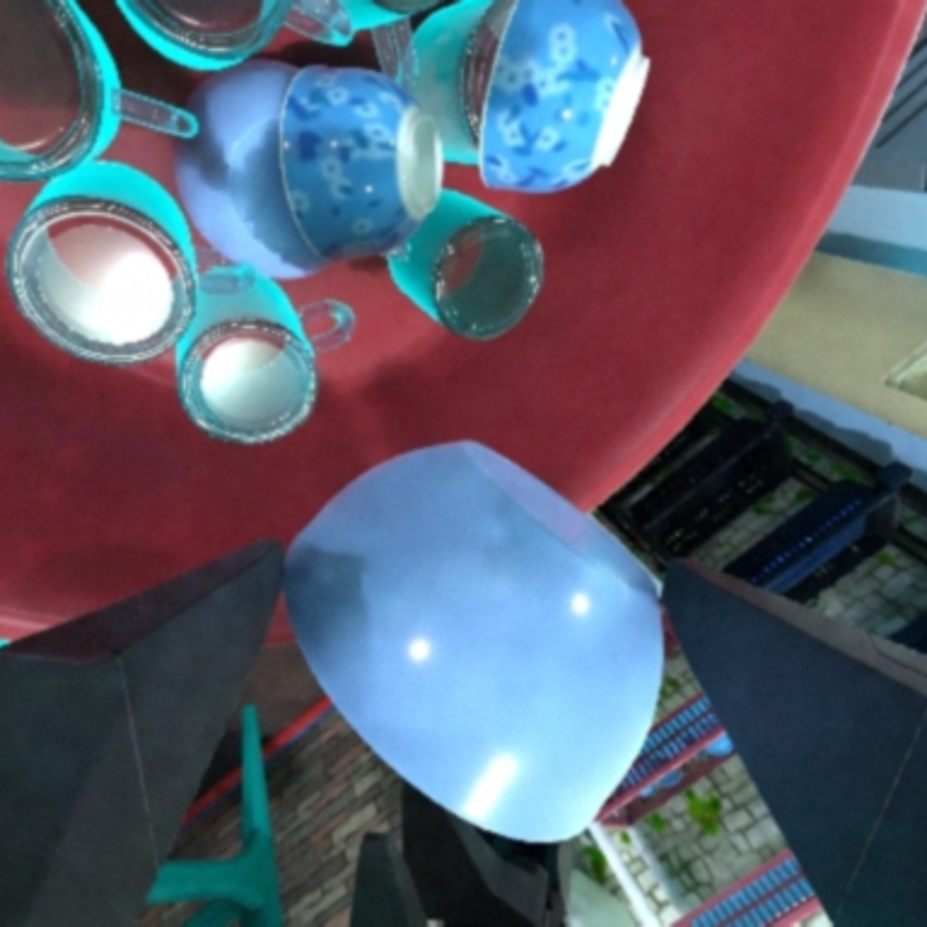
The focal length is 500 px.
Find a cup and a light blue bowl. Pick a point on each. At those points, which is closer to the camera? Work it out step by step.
Cup: pixel (457, 286), depth ≈ 24.8 cm
Light blue bowl: pixel (508, 686), depth ≈ 8.3 cm
Compare the depths: 8.3 < 24.8
Answer: light blue bowl
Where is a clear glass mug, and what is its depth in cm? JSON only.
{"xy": [13, 105], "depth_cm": 14.8}
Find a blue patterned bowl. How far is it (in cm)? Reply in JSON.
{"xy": [358, 136], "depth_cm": 19.7}
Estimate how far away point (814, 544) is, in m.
0.98
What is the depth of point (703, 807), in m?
1.12
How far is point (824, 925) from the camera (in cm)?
93.9
